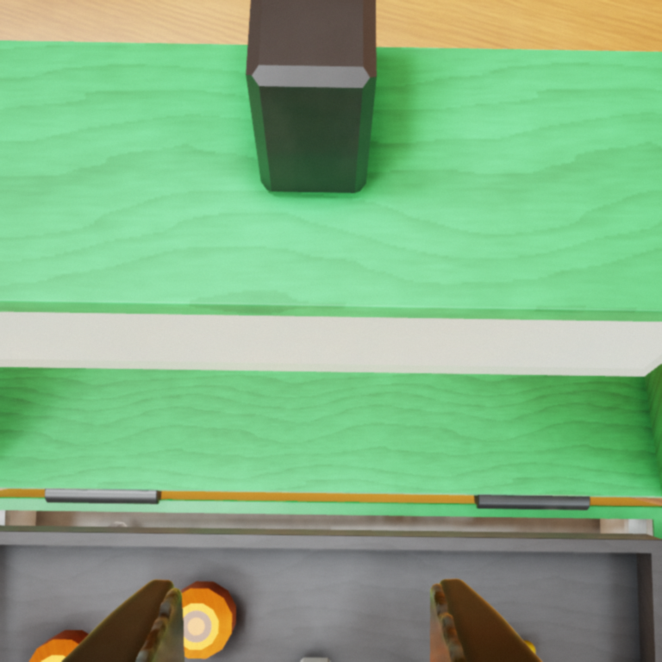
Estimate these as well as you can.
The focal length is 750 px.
Q: The gripper should point straight at the spot at pixel (331,656). How far must it move in each in-plane direction (cm)? Round it.
A: To line the gripper up with the spot at pixel (331,656), it should move 0 centimeters to the right and 11 centimeters down.
Q: My fingers vs the spot at pixel (191,464): how far apart, left to right (cm)? Round it.
A: The lateral offset of the spot at pixel (191,464) from the gripper fingertips is 4 centimeters to the left.
Q: How much up-down offset separates the spot at pixel (352,646) from the TCP's approach line in the tool frame (cm)? Round it.
A: In end-effector coordinates, the vertical delta from the gripper's pointing axis to the spot at pixel (352,646) is 11 centimeters down.
Q: If the end effector travels 22 centimeters straight along where it's pointed, does it stop short of the spot at pixel (191,464)?
A: No.
